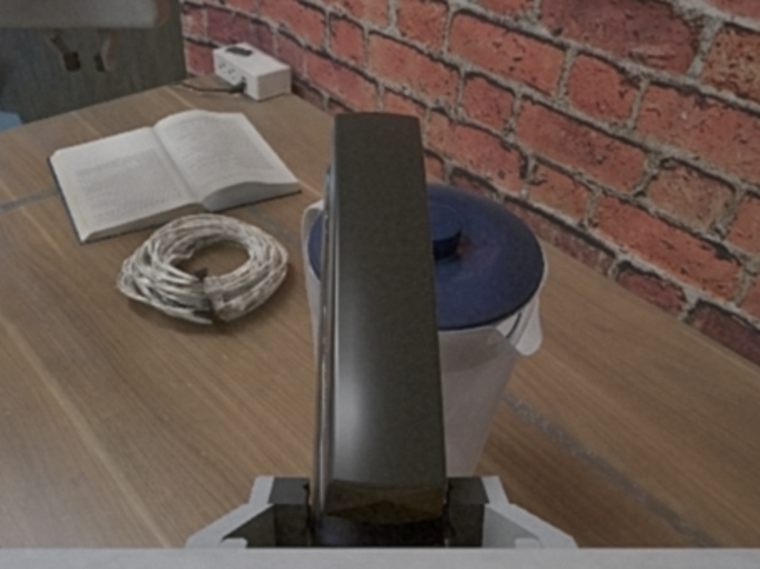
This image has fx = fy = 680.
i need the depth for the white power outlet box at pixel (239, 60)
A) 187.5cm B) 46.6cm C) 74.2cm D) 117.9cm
D)
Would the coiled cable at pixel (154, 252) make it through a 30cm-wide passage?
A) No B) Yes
B)
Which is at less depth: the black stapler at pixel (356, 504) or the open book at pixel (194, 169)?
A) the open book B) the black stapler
B)
